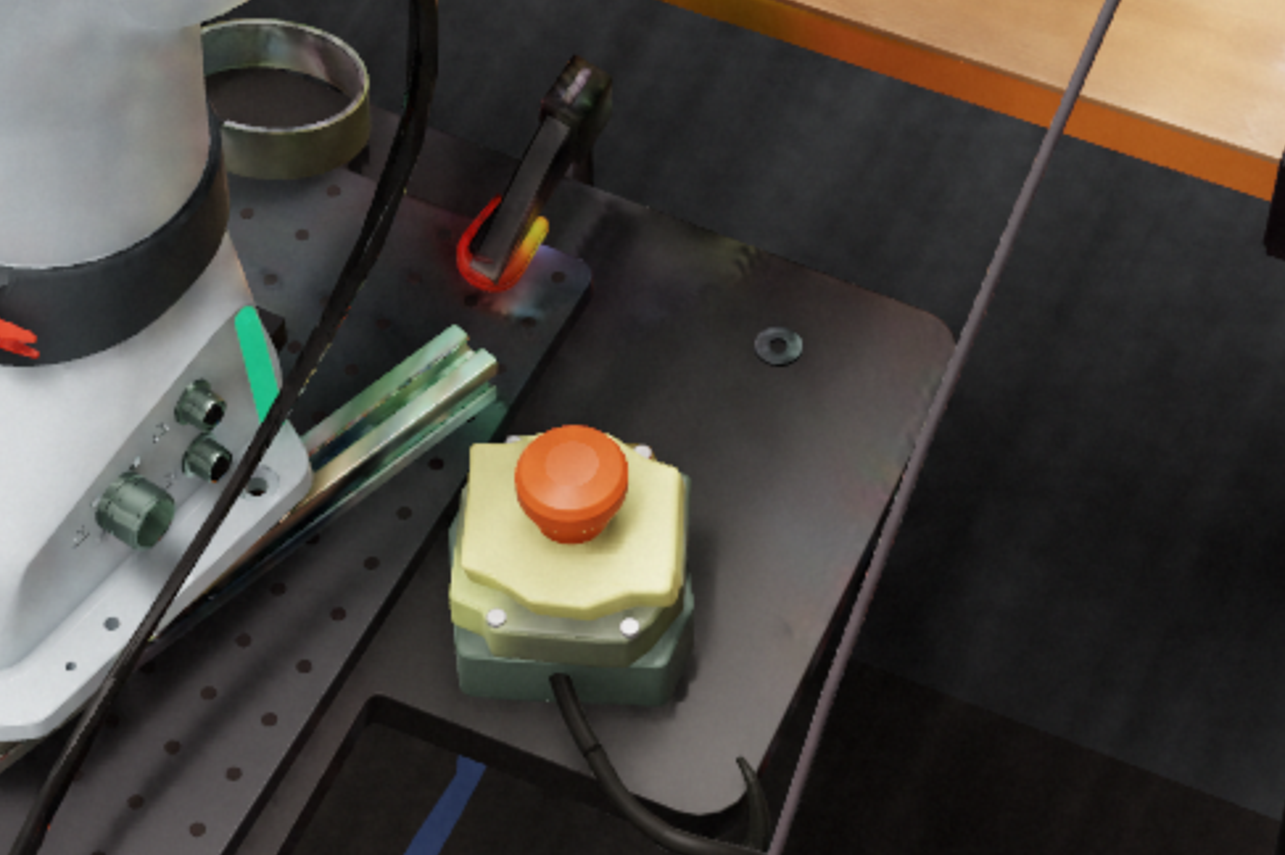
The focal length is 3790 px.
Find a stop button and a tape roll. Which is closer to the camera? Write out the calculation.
Stop button: at (544, 518), depth ≈ 134.4 cm
Tape roll: at (286, 157), depth ≈ 152.2 cm
Comparison: 134.4 < 152.2
Closer to the camera: stop button
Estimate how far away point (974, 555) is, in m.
2.450
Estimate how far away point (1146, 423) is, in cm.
251.7
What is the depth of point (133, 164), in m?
1.260
